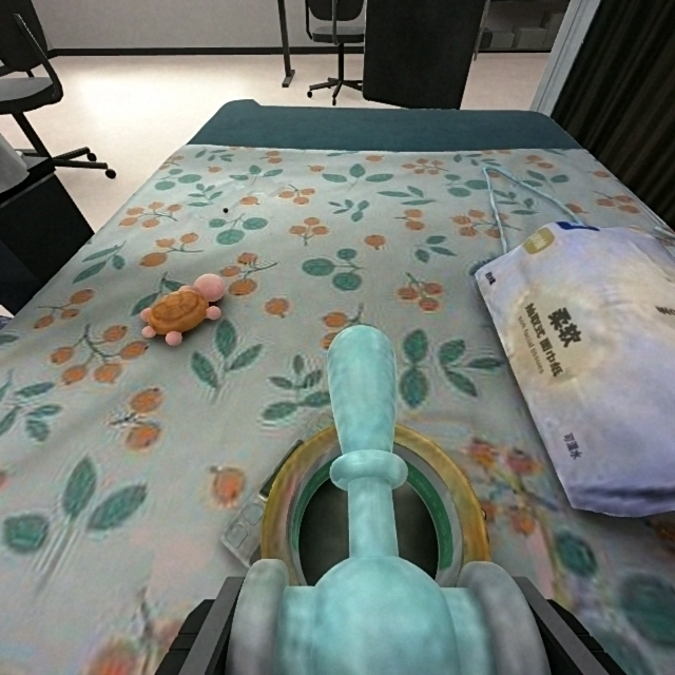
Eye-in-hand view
how much further forward from the fingertips to the toy turtle located at (184, 309)
Round it. -> 19 cm
Tell me the sideways distance I'd have to cover to line up with the toy turtle located at (184, 309). Round it. -> left 15 cm
